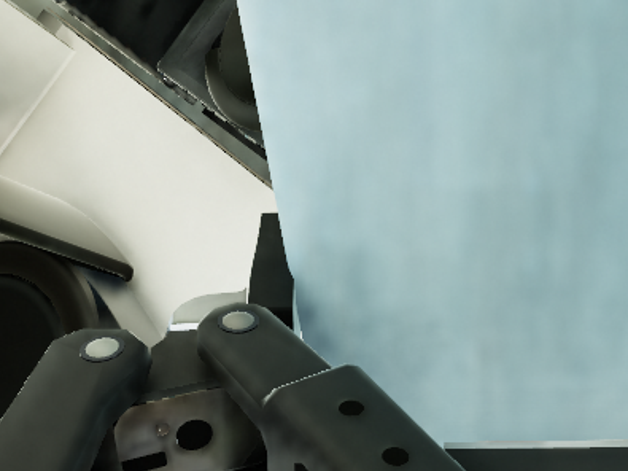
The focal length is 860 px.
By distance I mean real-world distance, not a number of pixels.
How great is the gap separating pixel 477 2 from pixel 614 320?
0.151 ft

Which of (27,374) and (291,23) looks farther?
(27,374)

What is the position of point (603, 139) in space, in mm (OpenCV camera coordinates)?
(32, -11, 95)

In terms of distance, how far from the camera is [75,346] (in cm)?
11.5

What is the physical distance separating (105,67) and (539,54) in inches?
19.50

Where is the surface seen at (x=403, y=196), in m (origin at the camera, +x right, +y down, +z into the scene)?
(0.011, -0.005, 0.104)

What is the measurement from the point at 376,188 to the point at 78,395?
0.147ft

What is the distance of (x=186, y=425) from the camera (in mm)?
117

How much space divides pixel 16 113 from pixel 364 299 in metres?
0.50

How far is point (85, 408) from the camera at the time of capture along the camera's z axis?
10.3 cm

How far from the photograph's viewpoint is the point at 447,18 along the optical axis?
90mm

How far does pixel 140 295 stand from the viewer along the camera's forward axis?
47.7 cm

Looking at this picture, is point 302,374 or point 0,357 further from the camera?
point 0,357

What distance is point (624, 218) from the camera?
0.10 m

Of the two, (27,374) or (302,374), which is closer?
(302,374)

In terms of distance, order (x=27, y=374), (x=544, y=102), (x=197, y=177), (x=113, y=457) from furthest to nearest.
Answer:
(x=197, y=177), (x=27, y=374), (x=113, y=457), (x=544, y=102)

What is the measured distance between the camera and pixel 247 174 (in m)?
0.47

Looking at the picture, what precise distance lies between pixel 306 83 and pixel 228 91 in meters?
0.34

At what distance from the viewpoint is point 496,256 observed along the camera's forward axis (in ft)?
0.34

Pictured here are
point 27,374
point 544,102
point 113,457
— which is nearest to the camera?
point 544,102

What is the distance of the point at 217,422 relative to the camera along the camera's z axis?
4.66 inches

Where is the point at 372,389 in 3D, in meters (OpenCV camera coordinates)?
(0.007, 0.017, 0.097)
